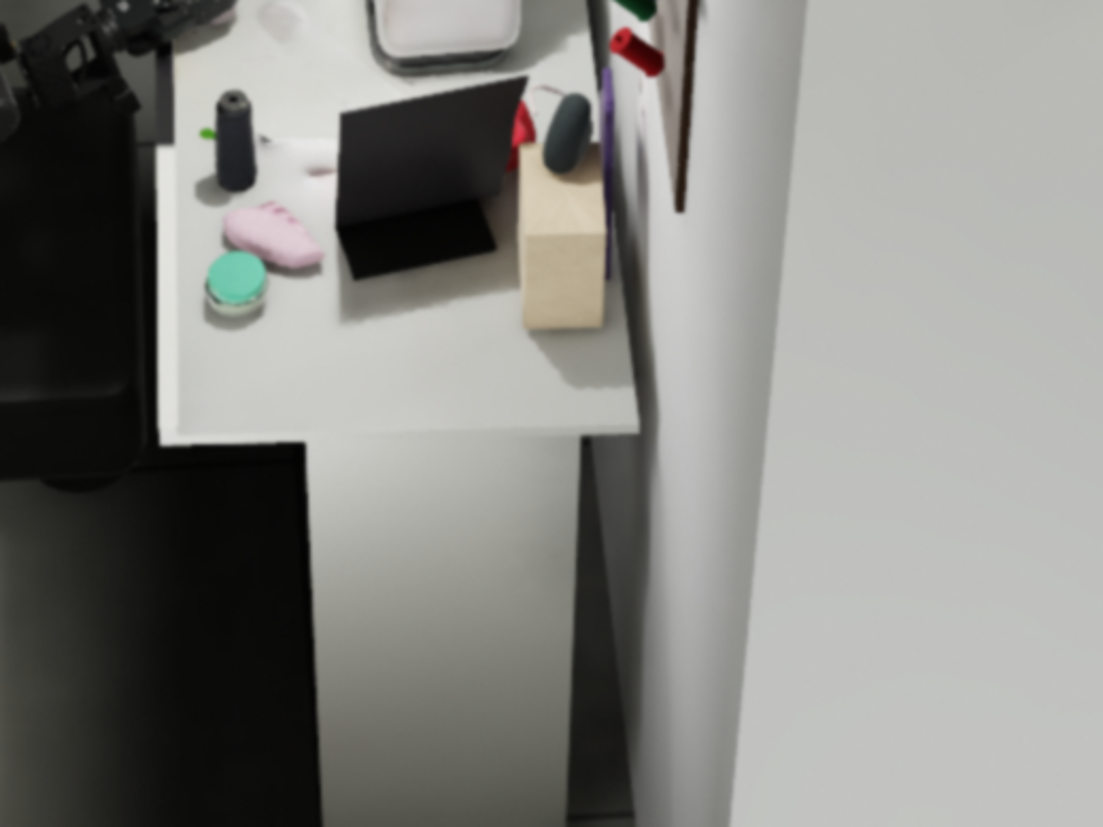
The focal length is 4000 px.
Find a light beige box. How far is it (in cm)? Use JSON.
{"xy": [564, 245], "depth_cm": 433.4}
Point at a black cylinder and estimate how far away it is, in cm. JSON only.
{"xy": [232, 124], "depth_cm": 448.9}
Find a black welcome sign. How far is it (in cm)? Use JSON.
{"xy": [392, 215], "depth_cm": 454.2}
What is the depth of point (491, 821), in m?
4.926
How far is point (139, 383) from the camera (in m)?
5.115
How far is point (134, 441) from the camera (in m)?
5.155
